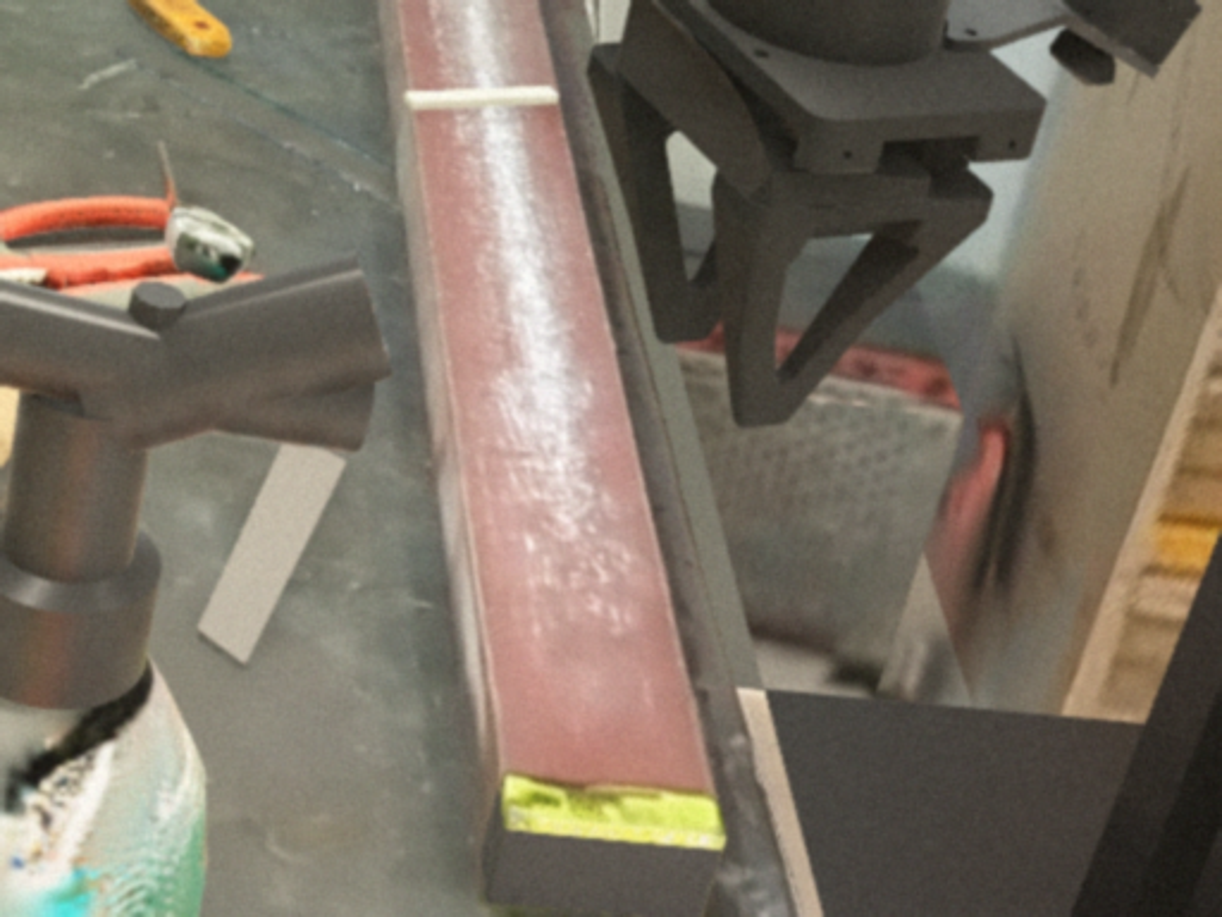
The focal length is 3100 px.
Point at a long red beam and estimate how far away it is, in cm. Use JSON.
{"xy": [581, 536], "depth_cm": 80.5}
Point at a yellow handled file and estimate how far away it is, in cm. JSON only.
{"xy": [177, 27], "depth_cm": 104.9}
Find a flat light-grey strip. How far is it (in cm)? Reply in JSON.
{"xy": [261, 581], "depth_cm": 80.2}
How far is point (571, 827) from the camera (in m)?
0.71
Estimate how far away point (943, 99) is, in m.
0.69
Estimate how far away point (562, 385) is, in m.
0.87
